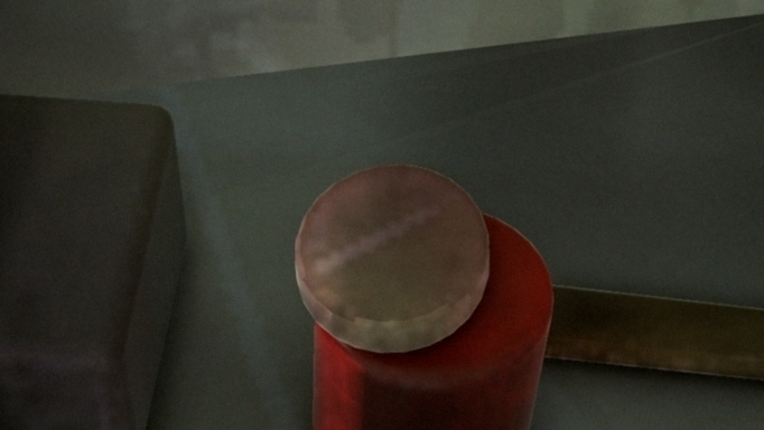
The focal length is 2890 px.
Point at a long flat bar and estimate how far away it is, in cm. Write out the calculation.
Location: (632, 323)
Edge pixels: (734, 376), (741, 306)
Size in pixels = sqrt((741 - 734)^2 + (376 - 306)^2) = 70 px
True size: about 2.2 cm
Depth = focal length * true size / size in pixels = 2890 * 2.2 / 70 = 90.8 cm
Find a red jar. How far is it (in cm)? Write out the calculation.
Location: (401, 398)
Edge pixels: (314, 346), (550, 320)
Size in pixels = sqrt((550 - 314)^2 + (346 - 320)^2) = 237 px
True size: about 6.9 cm
Depth = focal length * true size / size in pixels = 2890 * 6.9 / 237 = 84.1 cm
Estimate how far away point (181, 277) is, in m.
0.918
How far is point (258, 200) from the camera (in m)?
0.939
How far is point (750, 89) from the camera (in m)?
0.968
